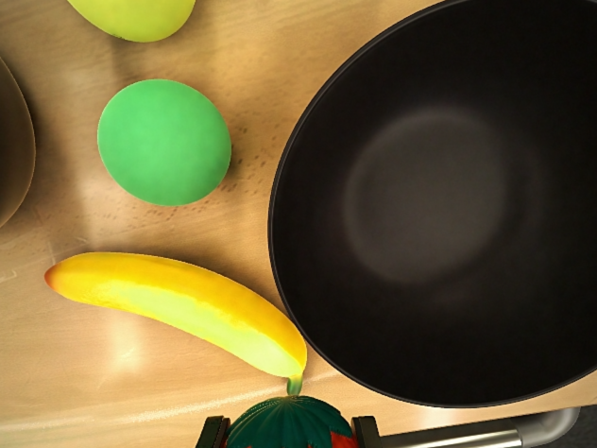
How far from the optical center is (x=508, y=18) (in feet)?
0.373

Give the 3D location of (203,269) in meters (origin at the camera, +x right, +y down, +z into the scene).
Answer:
(-0.057, 0.028, 0.186)

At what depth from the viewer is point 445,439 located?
0.863 feet

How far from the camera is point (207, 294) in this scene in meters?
0.173

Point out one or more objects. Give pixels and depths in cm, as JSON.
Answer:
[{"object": "yellow banana", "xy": [264, 327], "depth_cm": 17.7}, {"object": "green ball", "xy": [158, 155], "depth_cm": 12.8}]

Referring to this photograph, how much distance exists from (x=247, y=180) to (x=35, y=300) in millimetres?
178

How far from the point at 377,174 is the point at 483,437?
247mm

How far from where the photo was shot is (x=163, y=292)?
0.171m

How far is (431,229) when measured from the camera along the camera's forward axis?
18.7 centimetres

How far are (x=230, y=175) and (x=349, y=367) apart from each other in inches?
4.92

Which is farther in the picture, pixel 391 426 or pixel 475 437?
pixel 475 437

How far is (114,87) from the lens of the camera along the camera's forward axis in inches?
7.02

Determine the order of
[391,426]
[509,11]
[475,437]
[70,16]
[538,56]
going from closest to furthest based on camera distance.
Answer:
1. [509,11]
2. [538,56]
3. [70,16]
4. [391,426]
5. [475,437]

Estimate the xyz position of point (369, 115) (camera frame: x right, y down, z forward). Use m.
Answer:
(0.038, -0.057, 0.162)

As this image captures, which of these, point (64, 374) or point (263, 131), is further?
point (64, 374)

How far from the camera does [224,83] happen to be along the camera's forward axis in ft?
0.572

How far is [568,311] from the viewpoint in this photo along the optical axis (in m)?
0.154

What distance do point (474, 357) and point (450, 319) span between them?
24 millimetres
